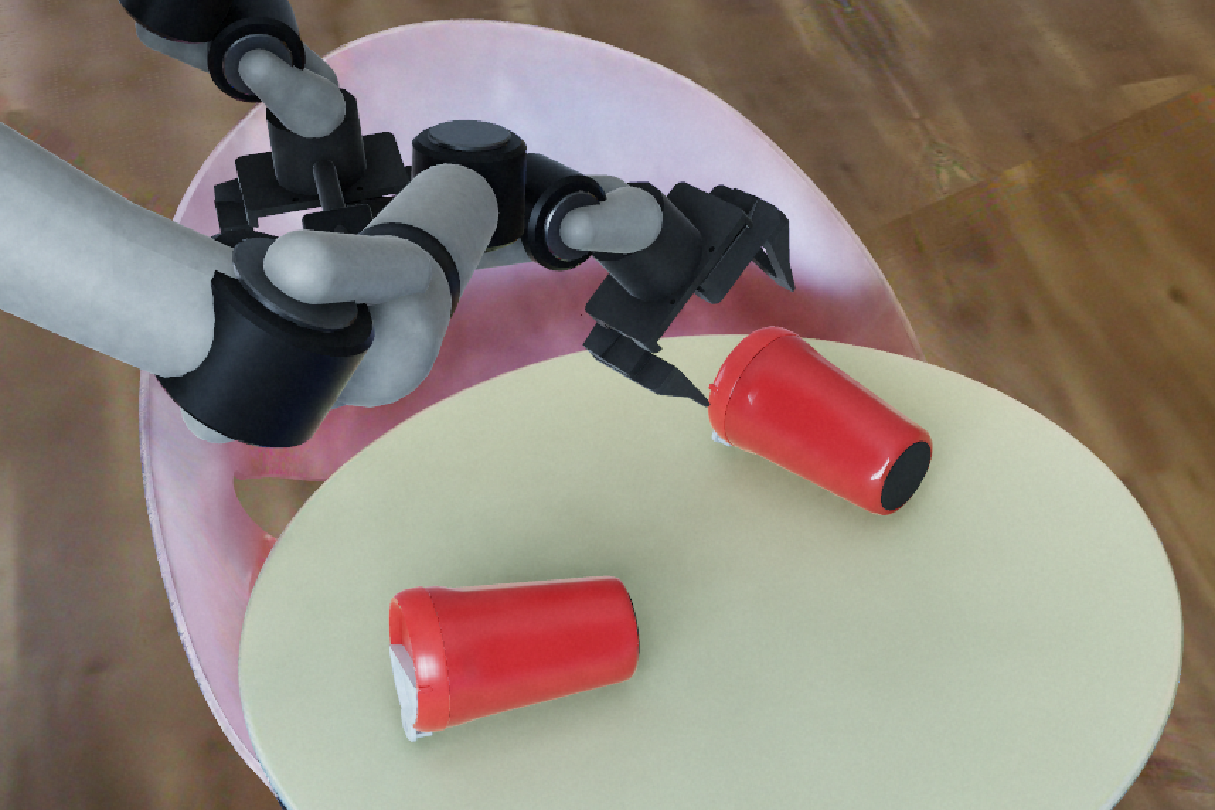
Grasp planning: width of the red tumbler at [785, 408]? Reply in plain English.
0.07 metres wide.
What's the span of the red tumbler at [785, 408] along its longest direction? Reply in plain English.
I make the red tumbler at [785, 408] about 0.14 metres.
